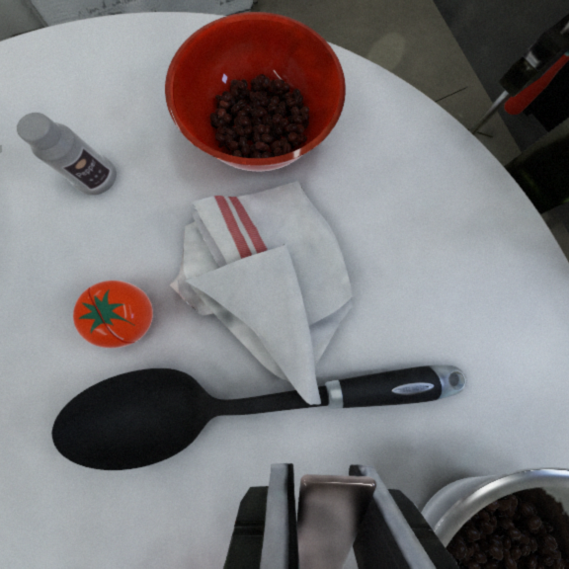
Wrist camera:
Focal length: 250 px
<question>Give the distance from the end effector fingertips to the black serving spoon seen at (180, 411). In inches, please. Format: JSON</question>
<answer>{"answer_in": 8}</answer>
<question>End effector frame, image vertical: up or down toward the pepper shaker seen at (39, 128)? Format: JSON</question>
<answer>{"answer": "up"}</answer>
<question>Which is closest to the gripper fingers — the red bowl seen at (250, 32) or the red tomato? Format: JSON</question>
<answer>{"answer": "red tomato"}</answer>
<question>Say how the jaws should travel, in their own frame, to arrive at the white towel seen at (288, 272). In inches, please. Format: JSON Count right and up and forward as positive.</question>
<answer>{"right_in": 0, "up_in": 3, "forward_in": 4}</answer>
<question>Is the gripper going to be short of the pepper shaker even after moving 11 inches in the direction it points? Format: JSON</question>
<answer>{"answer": false}</answer>
